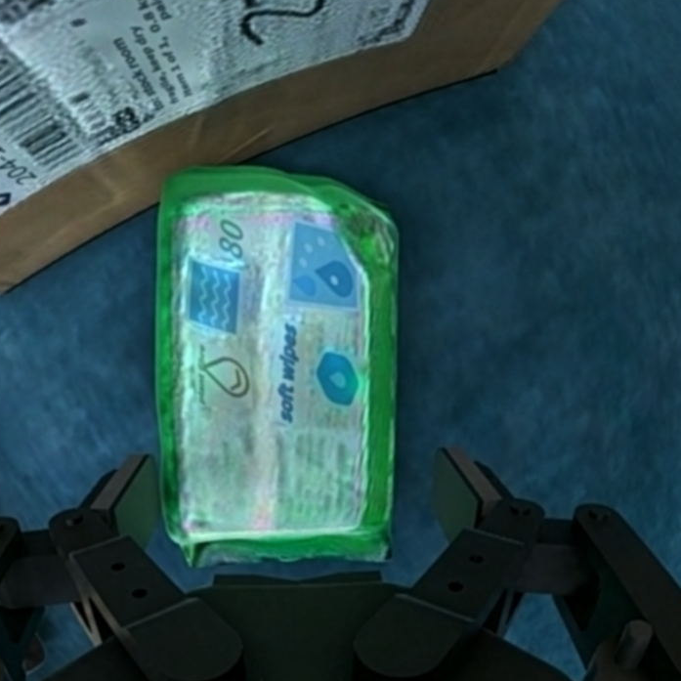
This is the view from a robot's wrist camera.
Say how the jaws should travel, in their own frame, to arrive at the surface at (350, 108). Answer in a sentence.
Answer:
Reaching the surface at (350, 108) means the fingers travel 2.1 cm to the right, 12.2 cm up and 4.4 cm forward.
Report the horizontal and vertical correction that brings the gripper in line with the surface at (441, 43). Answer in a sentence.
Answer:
In the wrist camera view, aligning the jaws with the surface at (441, 43) takes a move of 4.8 cm to the right and 14.1 cm up.
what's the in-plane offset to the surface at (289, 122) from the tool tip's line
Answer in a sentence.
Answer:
Centering the claw on the surface at (289, 122) means moving it 0.2 cm to the left and 11.3 cm up.
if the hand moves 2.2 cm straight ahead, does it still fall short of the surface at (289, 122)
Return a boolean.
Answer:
true
